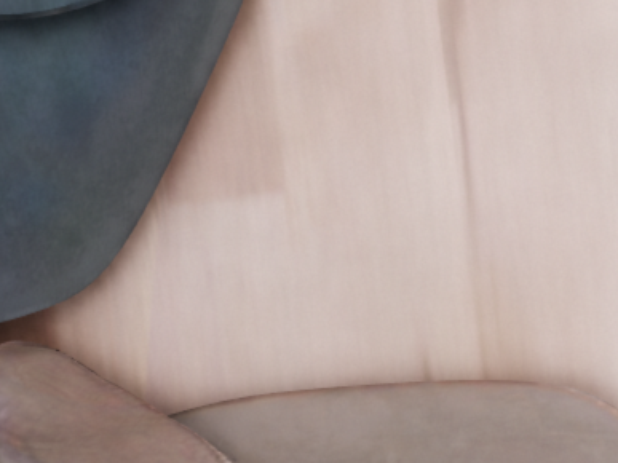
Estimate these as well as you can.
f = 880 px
### depth of the surface at (403, 431)
Roughly 21.6 cm.

### For this image, determine the depth of the surface at (10, 425).
Roughly 19.8 cm.

### If I'm looking through this camera, how far away is the surface at (575, 225)?
Roughly 22.6 cm.

### Not the pixel distance, the real one: how far is the surface at (216, 185) from the surface at (10, 425)?
Roughly 7.7 cm.

